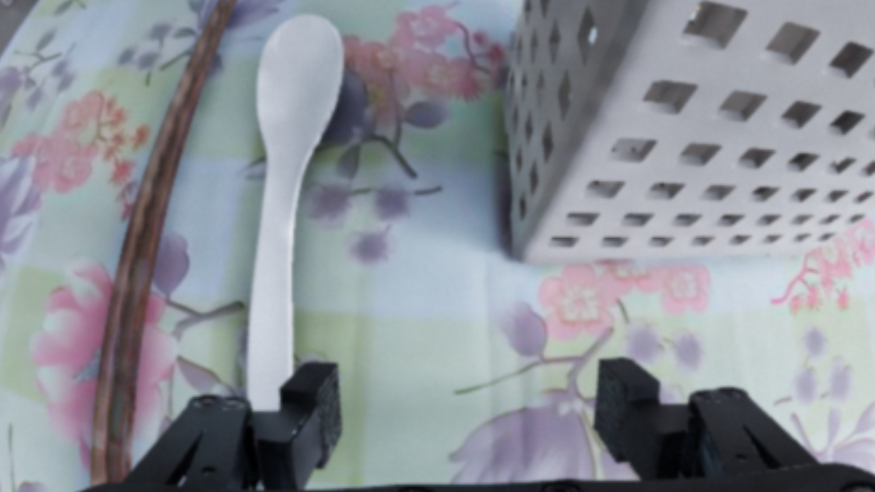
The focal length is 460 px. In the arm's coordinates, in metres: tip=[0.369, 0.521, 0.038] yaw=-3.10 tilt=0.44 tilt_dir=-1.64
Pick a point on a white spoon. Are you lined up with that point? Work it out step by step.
White spoon: pixel (281, 90)
Where the gripper would land: (455, 407)
Error right in the picture ≈ -0.075 m
Error up in the picture ≈ 0.123 m
Picture right, in the arm's axes = (cos(yaw), sin(yaw)) = (cos(-3.10), sin(-3.10)) = (-0.999, -0.042)
Picture up, in the arm's axes = (-sin(yaw), cos(yaw)) = (0.042, -0.999)
Move = error right * picture right + error up * picture up = -0.075 * (-0.999, -0.042) + 0.123 * (0.042, -0.999) = (0.080, -0.120) m
Goal = tip + move = (0.369, 0.521) + (0.080, -0.120) = (0.449, 0.401) m
Distance to move = sqrt(0.080^2 + (-0.120)^2) = 0.144 m
Lined up (within 0.02 m)? 0.144 >= 0.02, so no
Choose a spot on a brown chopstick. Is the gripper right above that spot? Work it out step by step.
Brown chopstick: pixel (122, 414)
Where the gripper would land: (455, 407)
Error right in the picture ≈ -0.119 m
Error up in the picture ≈ -0.015 m
Picture right, in the arm's axes = (cos(yaw), sin(yaw)) = (cos(-3.10), sin(-3.10)) = (-0.999, -0.042)
Picture up, in the arm's axes = (-sin(yaw), cos(yaw)) = (0.042, -0.999)
Move = error right * picture right + error up * picture up = -0.119 * (-0.999, -0.042) + (-0.015) * (0.042, -0.999) = (0.118, 0.020) m
Goal = tip + move = (0.369, 0.521) + (0.118, 0.020) = (0.487, 0.541) m
Distance to move = sqrt(0.118^2 + 0.020^2) = 0.120 m
Lined up (within 0.02 m)? 0.120 >= 0.02, so no
